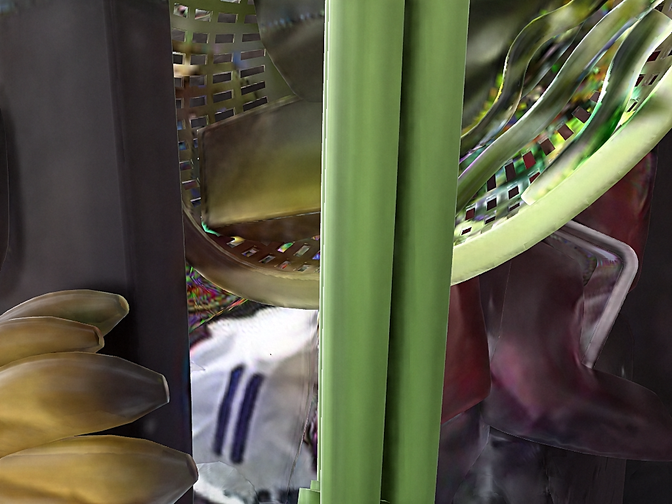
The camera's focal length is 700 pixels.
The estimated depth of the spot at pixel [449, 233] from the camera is 9 centimetres.
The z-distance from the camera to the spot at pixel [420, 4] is 8 centimetres.
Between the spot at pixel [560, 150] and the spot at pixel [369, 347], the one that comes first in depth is the spot at pixel [369, 347].
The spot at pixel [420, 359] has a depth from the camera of 9 centimetres.
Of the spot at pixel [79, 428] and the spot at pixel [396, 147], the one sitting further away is the spot at pixel [79, 428].
